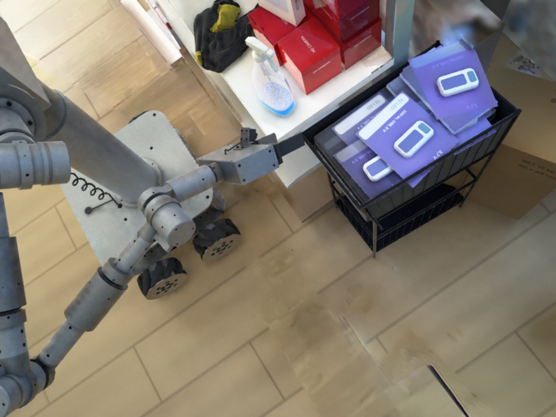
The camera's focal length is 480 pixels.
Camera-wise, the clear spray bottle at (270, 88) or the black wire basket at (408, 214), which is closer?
The clear spray bottle

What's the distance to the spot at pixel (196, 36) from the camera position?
1.30 metres

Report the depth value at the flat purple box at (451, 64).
1.17 metres

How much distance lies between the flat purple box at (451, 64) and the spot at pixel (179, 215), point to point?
0.80 metres

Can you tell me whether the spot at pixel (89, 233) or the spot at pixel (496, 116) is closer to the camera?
The spot at pixel (496, 116)

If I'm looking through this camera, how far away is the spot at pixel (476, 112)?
1.12 metres

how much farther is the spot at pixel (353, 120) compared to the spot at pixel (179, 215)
0.47 metres

